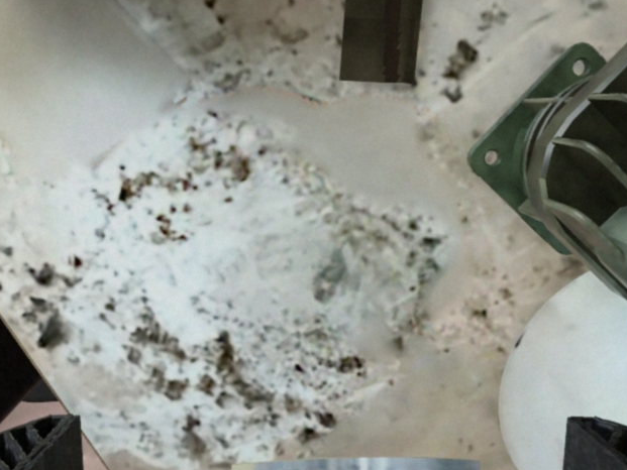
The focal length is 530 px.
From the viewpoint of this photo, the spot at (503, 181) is 26.5 centimeters away.
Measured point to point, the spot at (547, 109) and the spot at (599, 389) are 12.1 centimeters apart.
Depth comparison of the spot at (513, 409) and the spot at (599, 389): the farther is the spot at (513, 409).
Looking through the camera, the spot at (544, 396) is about 25.8 centimeters away.
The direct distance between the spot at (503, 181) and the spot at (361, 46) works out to 9.8 centimeters.
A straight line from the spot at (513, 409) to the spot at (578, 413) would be 6.1 centimeters long.
